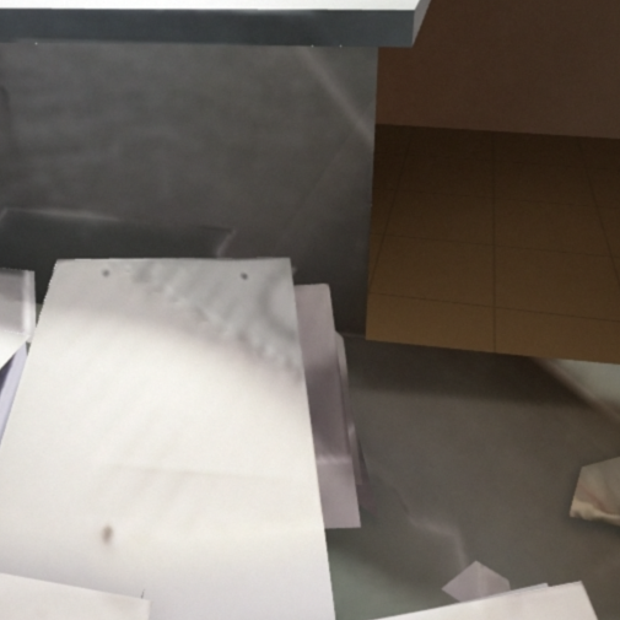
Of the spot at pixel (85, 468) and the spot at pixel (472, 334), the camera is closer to the spot at pixel (85, 468).
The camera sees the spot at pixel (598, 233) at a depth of 2.2m.
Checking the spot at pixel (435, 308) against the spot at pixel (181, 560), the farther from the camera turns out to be the spot at pixel (435, 308).
